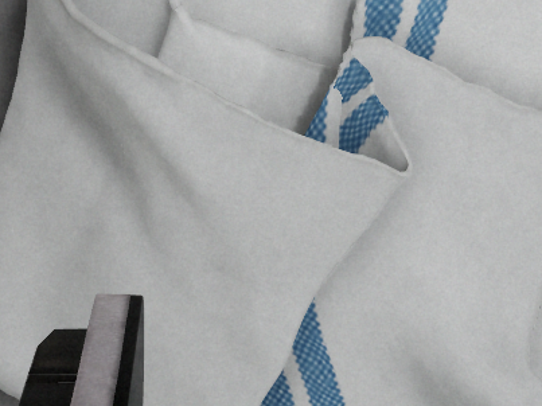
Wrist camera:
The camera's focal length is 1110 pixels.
depth to pixel 460,137 (millimeters) = 313
distance camera to pixel 119,100 (millimeters) = 272
pixel 402,274 camera distance (millimeters) = 321
